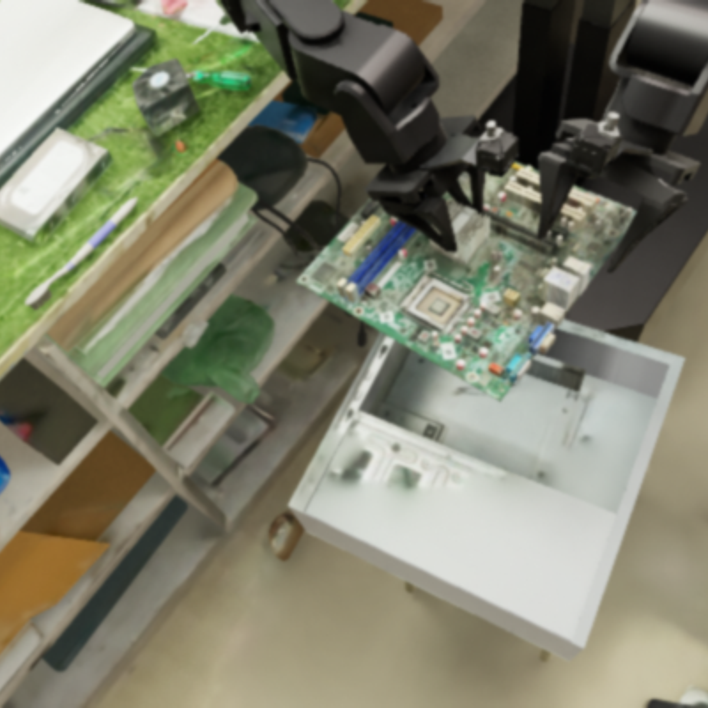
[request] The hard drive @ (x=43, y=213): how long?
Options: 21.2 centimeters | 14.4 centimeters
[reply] 14.4 centimeters
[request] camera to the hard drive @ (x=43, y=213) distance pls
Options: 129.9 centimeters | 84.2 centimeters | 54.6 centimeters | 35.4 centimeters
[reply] 84.2 centimeters
